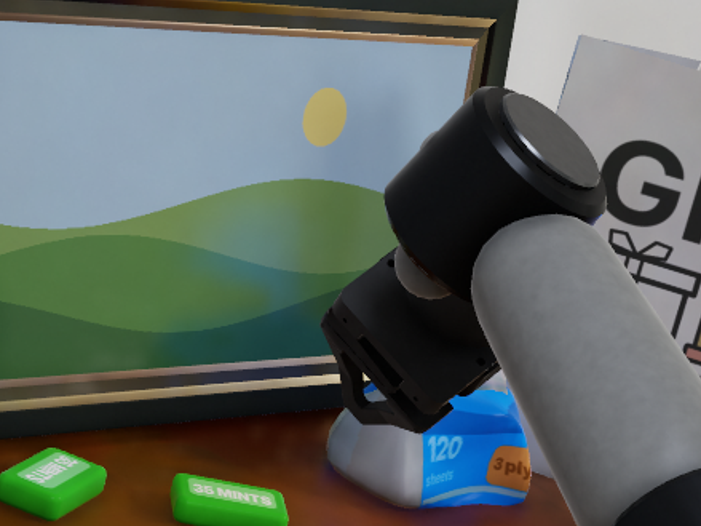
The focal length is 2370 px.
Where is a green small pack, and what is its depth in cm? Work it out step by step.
Location: (222, 514)
Edge pixels: (171, 496), (287, 517)
Size in pixels = sqrt((287 - 171)^2 + (517 - 496)^2) = 118 px
Actual size ≈ 8.2 cm
Depth = focal length * actual size / size in pixels = 2370 * 8.2 / 118 = 164.7 cm
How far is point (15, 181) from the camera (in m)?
1.651
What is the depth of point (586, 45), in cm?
182.2
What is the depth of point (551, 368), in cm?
79.4
